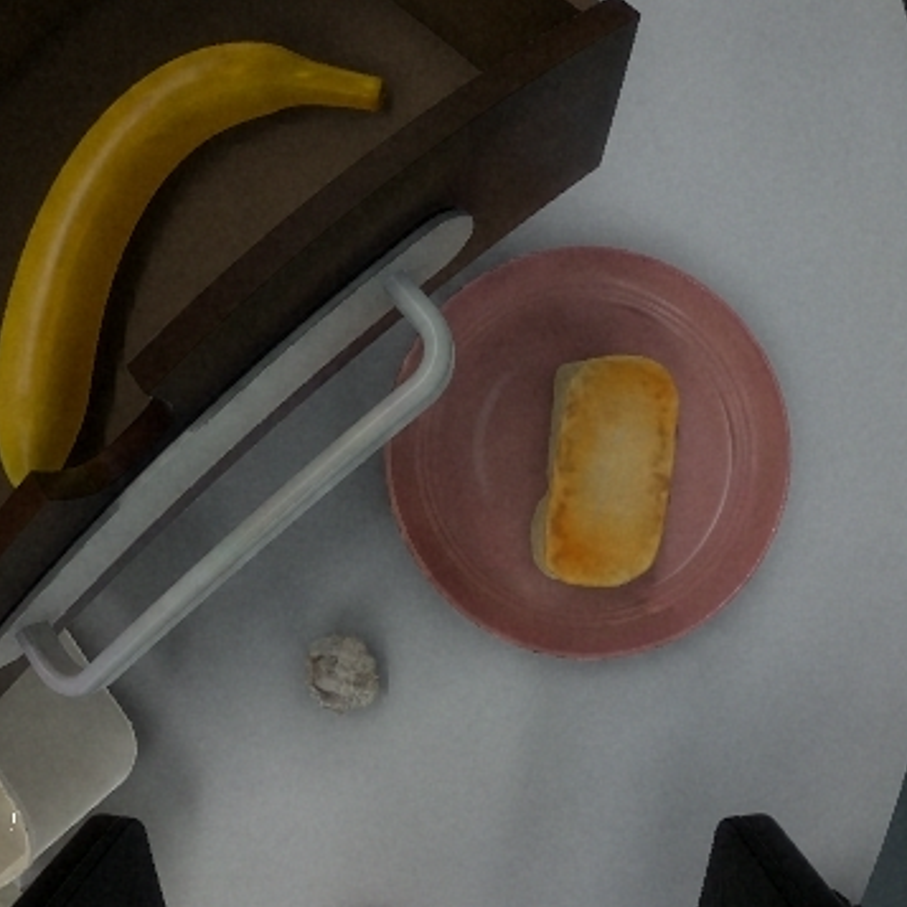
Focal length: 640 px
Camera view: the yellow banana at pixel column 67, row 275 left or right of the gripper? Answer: Left
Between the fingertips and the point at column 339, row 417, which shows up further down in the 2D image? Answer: The fingertips
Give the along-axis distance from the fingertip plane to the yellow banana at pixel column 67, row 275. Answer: 11.4 centimetres
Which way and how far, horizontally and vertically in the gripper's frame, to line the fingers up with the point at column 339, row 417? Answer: Left 5.4 centimetres, then up 6.0 centimetres
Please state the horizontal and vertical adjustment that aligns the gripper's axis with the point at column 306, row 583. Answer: Left 7.2 centimetres, then down 2.6 centimetres
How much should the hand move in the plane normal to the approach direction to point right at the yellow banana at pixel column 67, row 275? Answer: Left 12.3 centimetres, then up 10.7 centimetres
